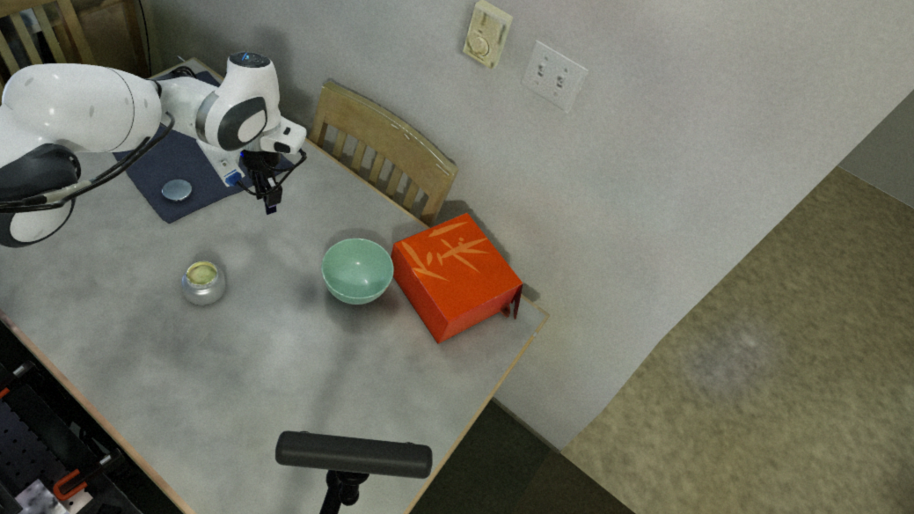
Width of the orange box at column 476, row 286 please.
0.2 metres
What distance separates the silver container at column 203, row 278 from the orange box at column 476, row 286?
0.6 metres
The orange box at column 476, row 286 — depth?
1.2 metres
